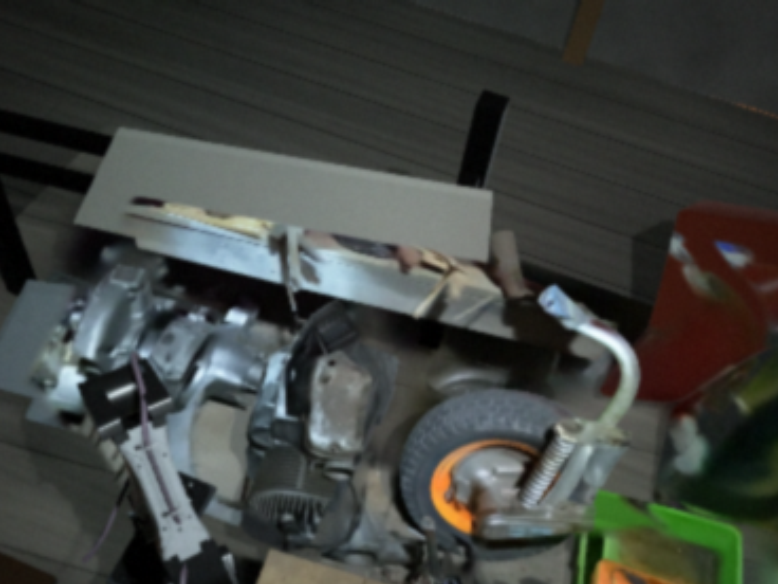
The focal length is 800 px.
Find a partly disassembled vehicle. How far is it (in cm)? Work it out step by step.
Location: (495, 445)
Endpoints: (478, 389), (594, 503)
Size in the image = sqrt((594 - 478)^2 + (503 - 389)^2) = 163 px
Physical size: about 30.2 cm
Depth = focal length * physical size / size in the image = 800 * 30.2 / 163 = 148.2 cm
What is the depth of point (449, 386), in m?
1.802
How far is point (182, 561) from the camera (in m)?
0.995
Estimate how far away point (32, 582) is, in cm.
130.7
